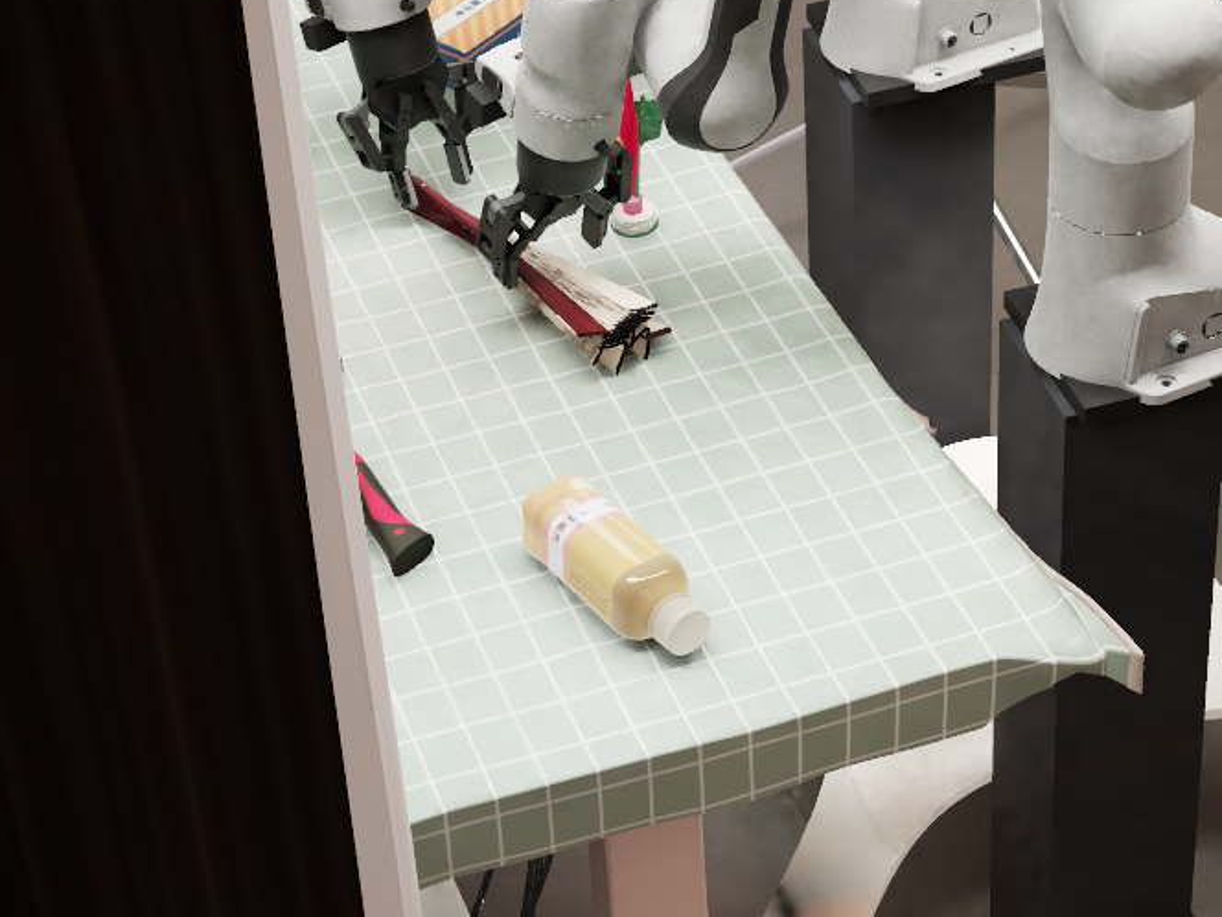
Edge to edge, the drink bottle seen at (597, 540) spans 0.07 meters.
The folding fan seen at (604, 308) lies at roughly 2.66 meters from the camera.
